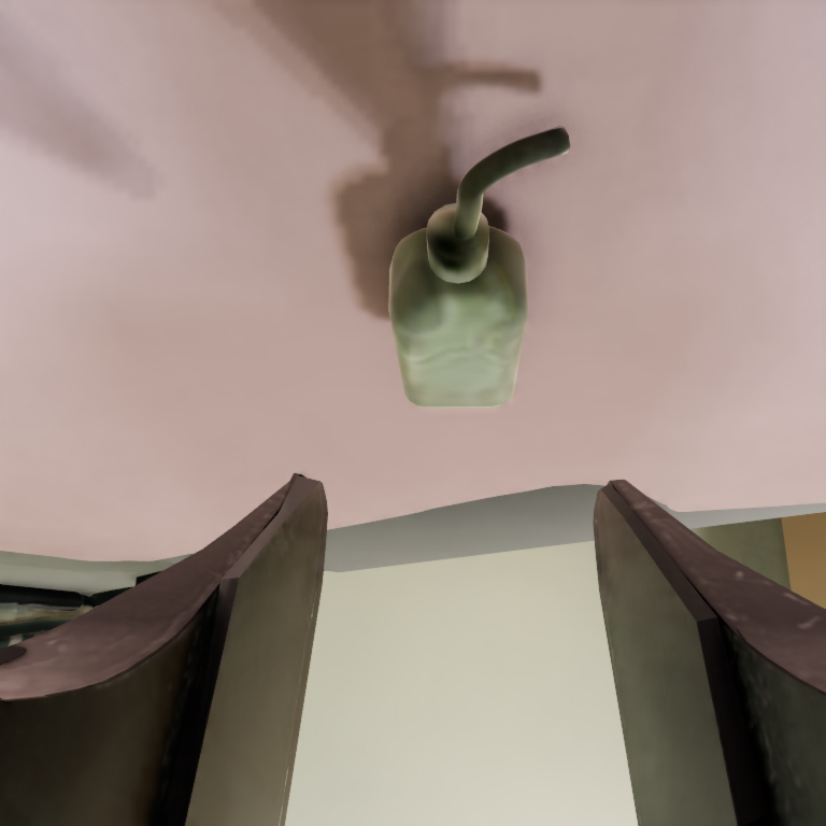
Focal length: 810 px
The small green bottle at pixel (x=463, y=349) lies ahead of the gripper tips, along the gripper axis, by 27mm.
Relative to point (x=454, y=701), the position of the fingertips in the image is higher.
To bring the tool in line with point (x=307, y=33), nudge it left.
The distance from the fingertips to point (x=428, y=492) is 218mm.
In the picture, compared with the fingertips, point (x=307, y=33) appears higher.
